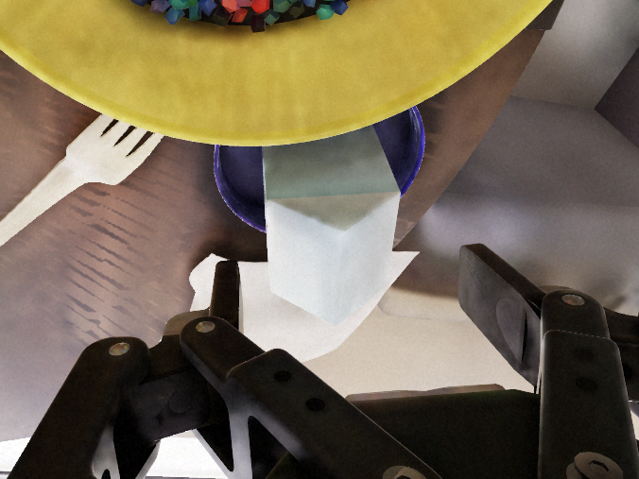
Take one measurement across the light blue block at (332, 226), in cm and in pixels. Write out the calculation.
Real span: about 4.8 cm
Opposite edges: (266, 231), (395, 222)
Span in pixels = sqrt((395 - 266)^2 + (231 - 222)^2) = 129 px
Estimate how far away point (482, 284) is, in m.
0.146
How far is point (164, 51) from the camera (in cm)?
16.1
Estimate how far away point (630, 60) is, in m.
1.011
